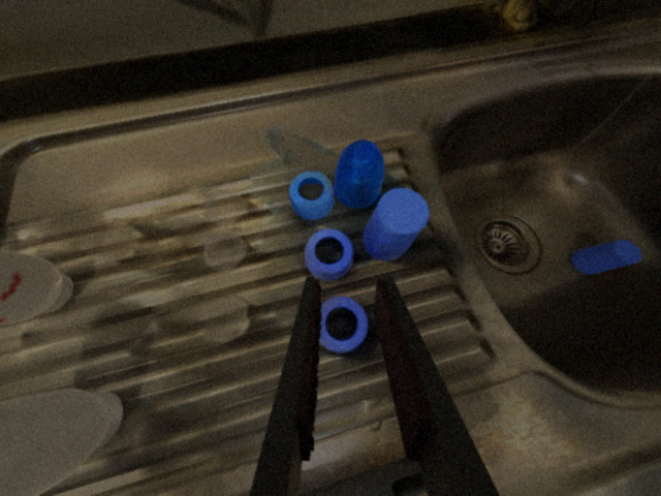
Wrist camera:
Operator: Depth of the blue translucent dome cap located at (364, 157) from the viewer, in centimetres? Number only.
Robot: 18.6
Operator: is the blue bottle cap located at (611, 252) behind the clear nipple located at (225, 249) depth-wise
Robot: yes
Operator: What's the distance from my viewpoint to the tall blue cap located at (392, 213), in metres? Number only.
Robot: 0.162
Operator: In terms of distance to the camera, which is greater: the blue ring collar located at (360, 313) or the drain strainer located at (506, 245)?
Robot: drain strainer
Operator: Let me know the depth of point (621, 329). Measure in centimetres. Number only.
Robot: 32.9
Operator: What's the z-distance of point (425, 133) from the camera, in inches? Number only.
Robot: 10.4
